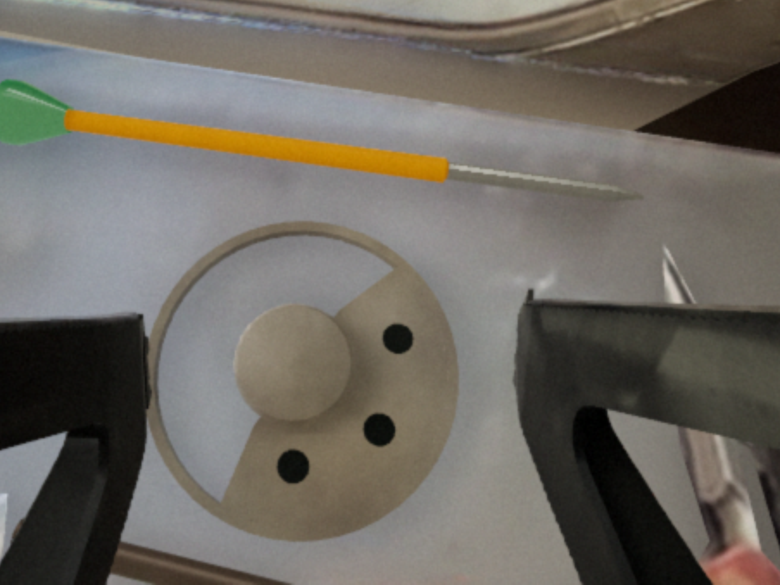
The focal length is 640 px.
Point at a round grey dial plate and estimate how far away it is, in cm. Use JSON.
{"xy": [382, 359], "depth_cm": 18.0}
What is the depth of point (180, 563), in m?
0.161
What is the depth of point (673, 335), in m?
0.049
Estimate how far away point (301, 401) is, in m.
0.170
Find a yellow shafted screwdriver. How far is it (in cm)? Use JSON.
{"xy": [38, 118], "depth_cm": 19.3}
